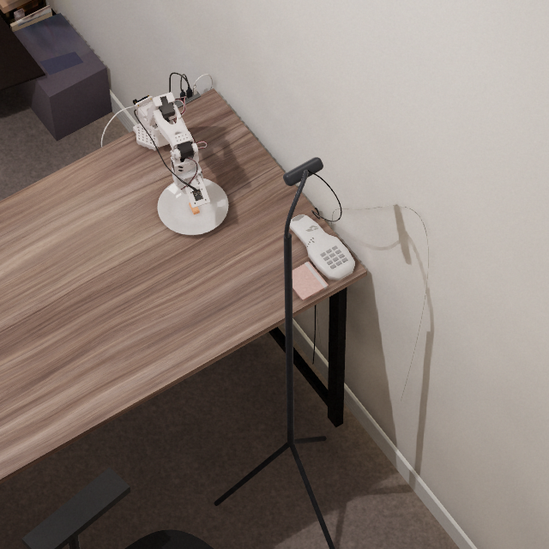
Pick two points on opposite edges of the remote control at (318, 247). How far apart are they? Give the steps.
True span ≈ 8.0 cm
Endpoints: (309, 258), (331, 235)
Apparent span = sqrt((331 - 309)^2 + (258 - 235)^2) = 32 px
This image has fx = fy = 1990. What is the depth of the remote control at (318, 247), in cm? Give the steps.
Distance from the camera = focal length * true span / apparent span = 1990 * 8.0 / 32 = 497.5 cm
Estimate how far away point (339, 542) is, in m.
5.190
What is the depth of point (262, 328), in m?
4.686
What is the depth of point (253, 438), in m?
5.367
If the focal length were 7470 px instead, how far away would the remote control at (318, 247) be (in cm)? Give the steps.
Distance from the camera = focal length * true span / apparent span = 7470 * 8.0 / 32 = 1867.5 cm
